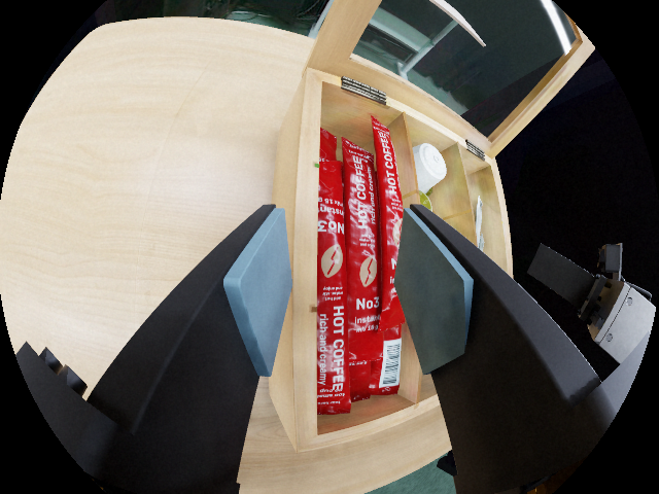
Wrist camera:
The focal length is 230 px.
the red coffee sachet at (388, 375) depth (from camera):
130 millimetres.
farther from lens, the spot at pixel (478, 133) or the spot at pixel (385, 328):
The spot at pixel (478, 133).
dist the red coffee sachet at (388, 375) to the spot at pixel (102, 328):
214 millimetres.
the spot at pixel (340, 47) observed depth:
110 millimetres.
